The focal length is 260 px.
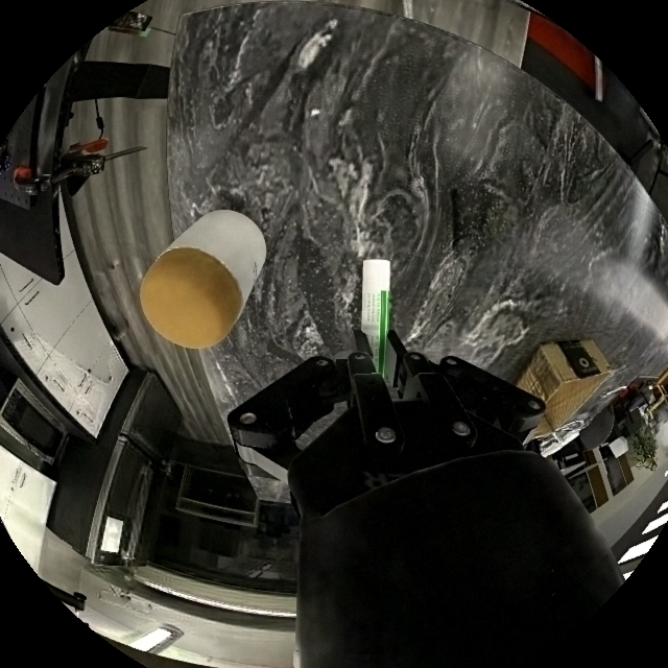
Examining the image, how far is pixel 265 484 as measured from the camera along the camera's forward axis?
0.909 metres

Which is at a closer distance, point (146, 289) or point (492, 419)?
point (492, 419)

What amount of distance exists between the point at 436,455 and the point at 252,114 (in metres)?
0.262

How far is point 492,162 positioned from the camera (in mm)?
182

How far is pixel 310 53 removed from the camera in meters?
0.125

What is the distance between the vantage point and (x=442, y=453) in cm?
7.2

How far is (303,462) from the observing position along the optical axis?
70 millimetres

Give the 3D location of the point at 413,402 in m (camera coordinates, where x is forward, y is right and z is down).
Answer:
(0.098, 0.031, 0.027)

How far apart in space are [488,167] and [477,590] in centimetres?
28.6

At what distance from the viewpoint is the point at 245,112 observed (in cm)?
15.9

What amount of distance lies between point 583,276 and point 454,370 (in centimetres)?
35.1

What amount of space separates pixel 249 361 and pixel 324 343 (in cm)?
11.9

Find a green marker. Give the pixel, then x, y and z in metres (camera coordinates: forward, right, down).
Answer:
(380, 305), at (0.156, 0.028, -0.017)

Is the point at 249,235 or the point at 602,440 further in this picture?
the point at 602,440

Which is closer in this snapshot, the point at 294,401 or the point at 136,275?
the point at 294,401

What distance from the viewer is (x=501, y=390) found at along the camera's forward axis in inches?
3.86

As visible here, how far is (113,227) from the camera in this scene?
42.83 inches

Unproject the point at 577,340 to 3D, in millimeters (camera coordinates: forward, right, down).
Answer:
(342, 454, 13)
